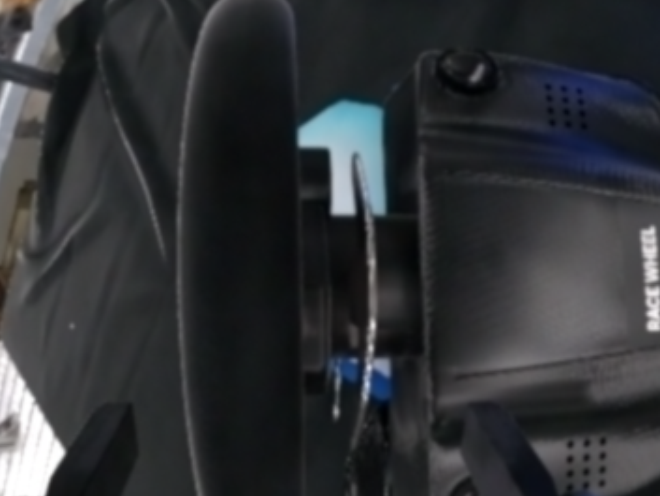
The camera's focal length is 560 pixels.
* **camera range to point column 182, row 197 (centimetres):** 14.1
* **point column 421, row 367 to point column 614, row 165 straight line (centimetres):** 13.2
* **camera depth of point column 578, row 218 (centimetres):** 22.1
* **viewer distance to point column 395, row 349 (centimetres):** 25.1
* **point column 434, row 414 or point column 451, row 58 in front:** point column 434, row 414
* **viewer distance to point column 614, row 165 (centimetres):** 23.7
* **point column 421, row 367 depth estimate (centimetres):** 25.8
